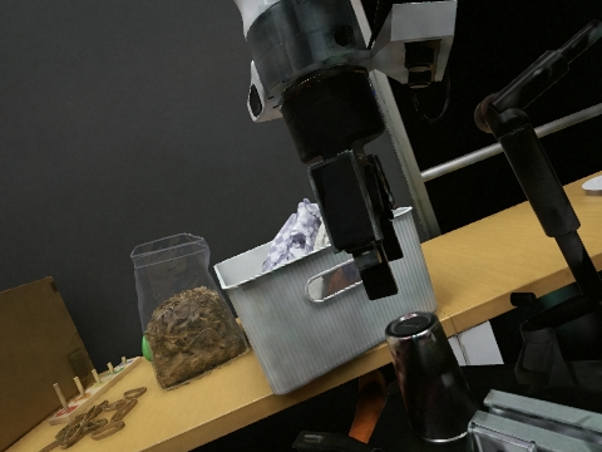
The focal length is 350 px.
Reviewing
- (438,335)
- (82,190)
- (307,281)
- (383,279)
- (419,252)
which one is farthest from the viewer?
(82,190)

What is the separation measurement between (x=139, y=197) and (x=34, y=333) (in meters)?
0.364

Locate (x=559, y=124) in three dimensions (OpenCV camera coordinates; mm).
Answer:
(795, -310, 1028)

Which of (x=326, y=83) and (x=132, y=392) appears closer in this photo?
(x=326, y=83)

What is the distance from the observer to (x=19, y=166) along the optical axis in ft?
3.014

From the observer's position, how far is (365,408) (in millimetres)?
536

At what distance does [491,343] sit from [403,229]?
21.1cm

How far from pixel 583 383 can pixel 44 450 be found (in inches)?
28.72

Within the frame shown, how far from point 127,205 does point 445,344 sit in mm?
872

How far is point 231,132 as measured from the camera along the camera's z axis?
0.944 metres

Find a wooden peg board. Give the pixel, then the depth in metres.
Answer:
(69, 409), 0.698 metres

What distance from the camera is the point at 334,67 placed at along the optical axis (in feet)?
0.830

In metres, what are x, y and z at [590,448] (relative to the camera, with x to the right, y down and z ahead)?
(0.154, 0.118, 0.180)

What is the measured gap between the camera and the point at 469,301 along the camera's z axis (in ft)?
1.678

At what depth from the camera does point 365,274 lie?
24.8cm

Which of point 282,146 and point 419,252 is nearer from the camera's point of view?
point 419,252

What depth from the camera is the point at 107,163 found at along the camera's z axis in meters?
0.930

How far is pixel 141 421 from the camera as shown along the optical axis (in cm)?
56.0

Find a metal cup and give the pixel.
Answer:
[430,391]
